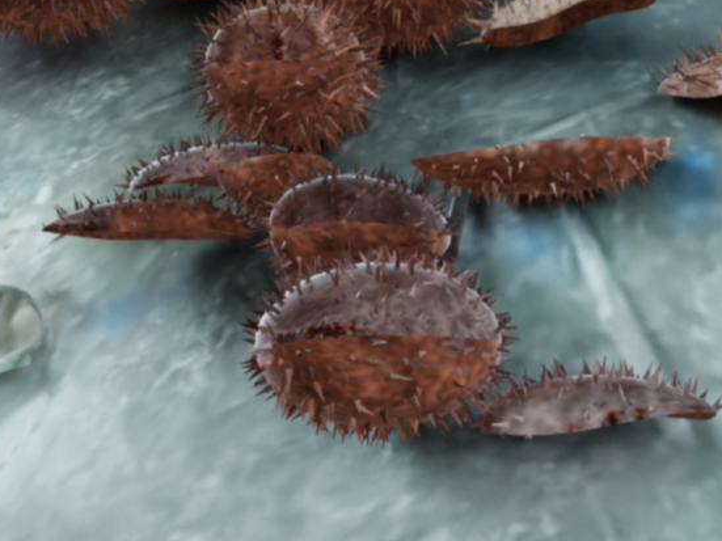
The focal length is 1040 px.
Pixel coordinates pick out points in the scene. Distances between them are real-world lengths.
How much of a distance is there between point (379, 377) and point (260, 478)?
1.59 inches

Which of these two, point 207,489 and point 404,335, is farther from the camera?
point 207,489

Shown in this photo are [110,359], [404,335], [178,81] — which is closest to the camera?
[404,335]

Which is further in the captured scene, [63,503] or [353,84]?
[353,84]

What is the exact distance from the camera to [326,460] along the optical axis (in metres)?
0.165

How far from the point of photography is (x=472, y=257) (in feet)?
0.622

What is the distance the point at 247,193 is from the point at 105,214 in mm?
25

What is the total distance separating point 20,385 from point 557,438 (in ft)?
0.332

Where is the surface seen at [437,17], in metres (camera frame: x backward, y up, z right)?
(-0.220, 0.054, 0.016)

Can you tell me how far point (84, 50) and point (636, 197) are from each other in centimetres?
16.6

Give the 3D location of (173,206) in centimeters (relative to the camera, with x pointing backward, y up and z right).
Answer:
(-19.0, 1.2, -3.4)

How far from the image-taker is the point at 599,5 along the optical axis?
0.226 meters

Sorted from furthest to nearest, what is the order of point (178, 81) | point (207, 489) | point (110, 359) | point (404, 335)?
1. point (178, 81)
2. point (110, 359)
3. point (207, 489)
4. point (404, 335)

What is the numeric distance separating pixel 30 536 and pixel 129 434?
0.075 ft

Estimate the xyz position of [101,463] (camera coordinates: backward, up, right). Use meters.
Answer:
(-0.176, -0.033, -0.044)

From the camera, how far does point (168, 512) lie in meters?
0.165

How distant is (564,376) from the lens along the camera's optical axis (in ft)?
0.470

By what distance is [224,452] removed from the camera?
0.562 ft

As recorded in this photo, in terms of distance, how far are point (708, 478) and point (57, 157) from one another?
170mm

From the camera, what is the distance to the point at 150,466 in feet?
0.568

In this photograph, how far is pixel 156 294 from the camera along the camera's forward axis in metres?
0.204

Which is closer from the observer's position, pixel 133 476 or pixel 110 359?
pixel 133 476

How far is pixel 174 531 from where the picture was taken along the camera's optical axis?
0.533 ft
